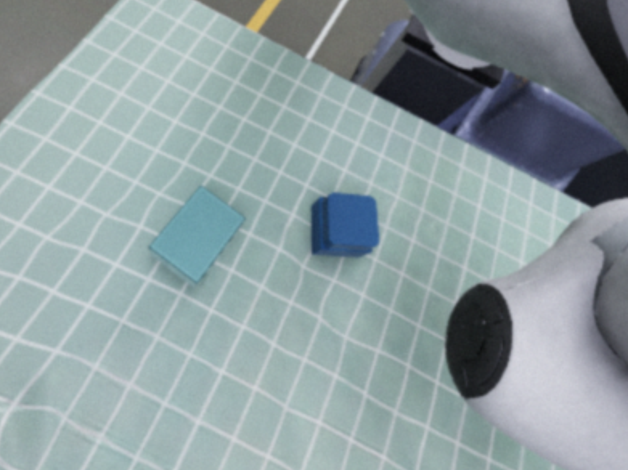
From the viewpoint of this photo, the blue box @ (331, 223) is 0.460 meters away.
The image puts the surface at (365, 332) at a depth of 0.511 meters.
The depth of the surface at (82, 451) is 0.398 meters.
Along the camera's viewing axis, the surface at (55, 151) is 0.433 meters out.
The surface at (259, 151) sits 0.514 meters from the camera.
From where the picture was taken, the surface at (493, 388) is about 0.263 meters away.
